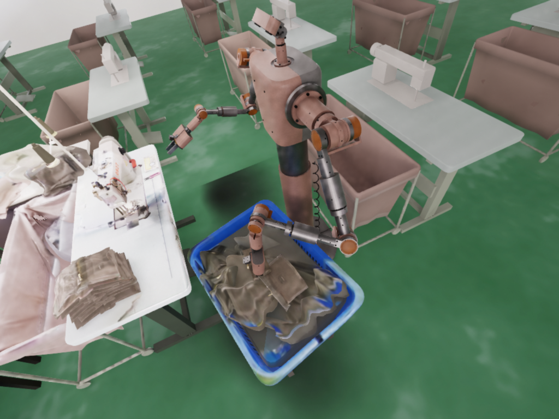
Depth order question: does the spot at pixel 442,108 come after the pouch at 71,275 going away from the camera? Return JSON. -> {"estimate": true}
Report the depth value at the white sewing machine at 123,179. (in feet) Roughly is fine. Return JSON. -> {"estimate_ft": 5}
Which is nearer in depth, the spot at pixel 261,267 or the spot at pixel 420,187? Return JSON. -> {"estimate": "spot at pixel 261,267"}
Give the 3D distance separating the spot at pixel 261,267 and the white sewing machine at 123,179. (in feet) Roughly is fine. Return JSON. -> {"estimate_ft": 4}
How much distance separates the camera from the spot at pixel 55,203? (in feet) Roughly is fine. Return JSON. -> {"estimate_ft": 6}
what is distance of the spot at pixel 378,157 to the camera
(in feet) Roughly is fine. Return JSON. -> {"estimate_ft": 6}
